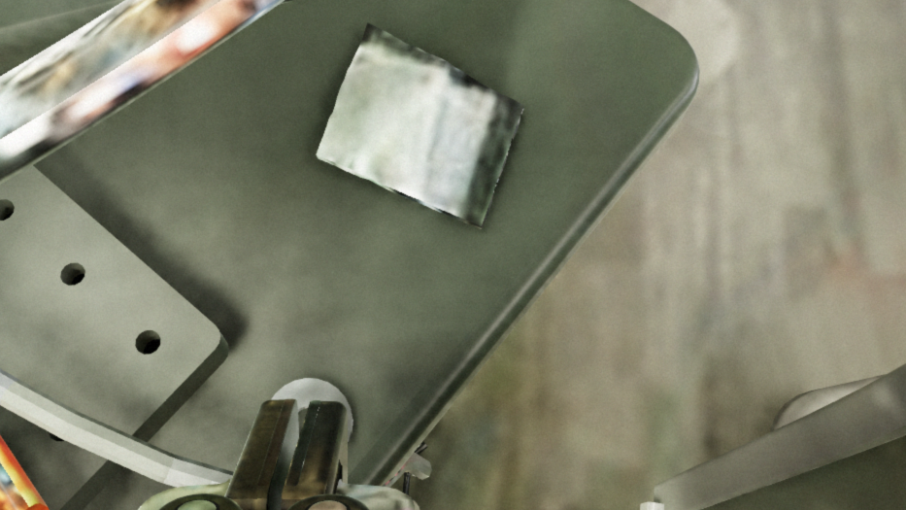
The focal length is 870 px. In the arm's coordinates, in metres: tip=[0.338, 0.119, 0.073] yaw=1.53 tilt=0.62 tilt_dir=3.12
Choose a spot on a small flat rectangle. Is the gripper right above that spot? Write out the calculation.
Small flat rectangle: at (402, 142)
Spot straight below the gripper: (327, 483)
Offset right in the picture ~ 0.017 m
Offset up in the picture ~ 0.086 m
Picture right, in the arm's axes = (cos(yaw), sin(yaw)) = (cos(1.53), sin(1.53)) = (0.041, 0.999)
Picture up, in the arm's axes = (-sin(yaw), cos(yaw)) = (-0.999, 0.041)
Move = offset right * picture right + offset up * picture up = 0.017 * (0.041, 0.999) + 0.086 * (-0.999, 0.041) = (-0.085, 0.021) m
Goal = tip + move = (0.338, 0.119) + (-0.085, 0.021) = (0.253, 0.140) m
Distance to move = sqrt((-0.085)**2 + 0.021**2) = 0.088 m
Lined up (within 0.02 m)? 0.088 >= 0.02, so no
